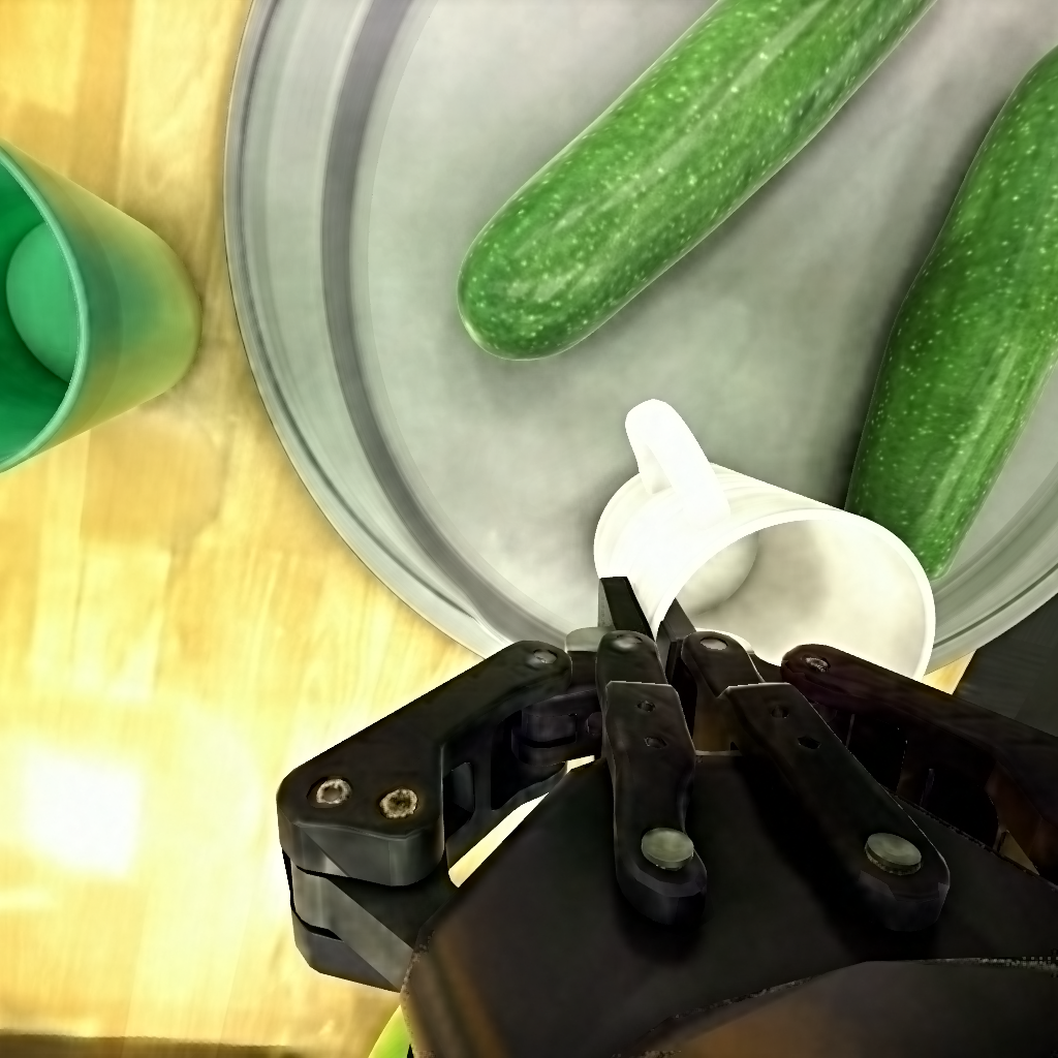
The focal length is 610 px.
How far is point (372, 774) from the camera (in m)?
0.086
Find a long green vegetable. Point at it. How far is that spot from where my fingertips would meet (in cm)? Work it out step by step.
Where the fingertips would meet: at (633, 609), depth: about 17.1 cm
Long green vegetable: at (541, 307), depth: about 16.4 cm
Forward = object depth - fingertip depth = 16.4 - 17.1 = -0.7 cm
Right of the fingertips: about -2.6 cm
Down from the fingertips: about -8.2 cm
Distance = sqrt(forward^2 + right^2 + down^2) = sqrt((-0.7)^2 + (-2.6)^2 + (-8.2)^2) = 8.6 cm
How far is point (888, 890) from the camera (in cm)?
6.6
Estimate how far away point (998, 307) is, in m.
0.184
